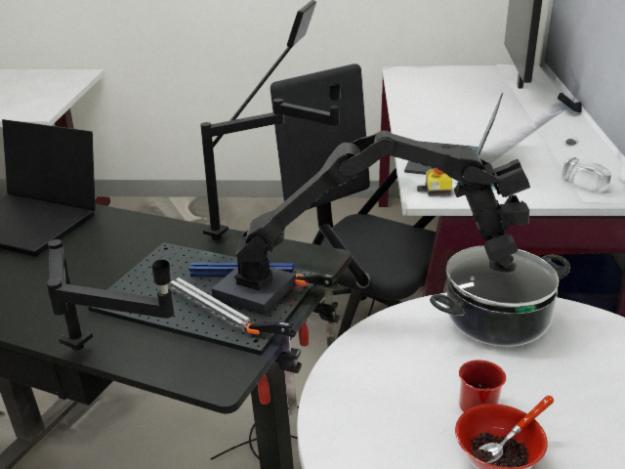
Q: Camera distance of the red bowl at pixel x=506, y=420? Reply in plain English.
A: Along the camera's viewing axis, the red bowl at pixel x=506, y=420 is 1.37 metres out.
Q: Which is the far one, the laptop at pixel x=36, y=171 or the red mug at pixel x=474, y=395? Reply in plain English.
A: Of the two, the laptop at pixel x=36, y=171 and the red mug at pixel x=474, y=395, the farther is the laptop.
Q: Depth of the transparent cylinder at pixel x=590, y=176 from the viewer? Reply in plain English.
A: The distance from the camera to the transparent cylinder at pixel x=590, y=176 is 2.27 metres.
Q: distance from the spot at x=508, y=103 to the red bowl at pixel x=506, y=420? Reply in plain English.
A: The segment joining the spot at x=508, y=103 and the red bowl at pixel x=506, y=420 has a length of 1.96 metres.
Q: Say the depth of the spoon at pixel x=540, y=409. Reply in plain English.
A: The distance between the lens and the spoon at pixel x=540, y=409 is 1.33 metres.
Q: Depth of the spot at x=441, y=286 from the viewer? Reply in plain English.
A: From where the picture was taken, the spot at x=441, y=286 is about 2.37 metres away.
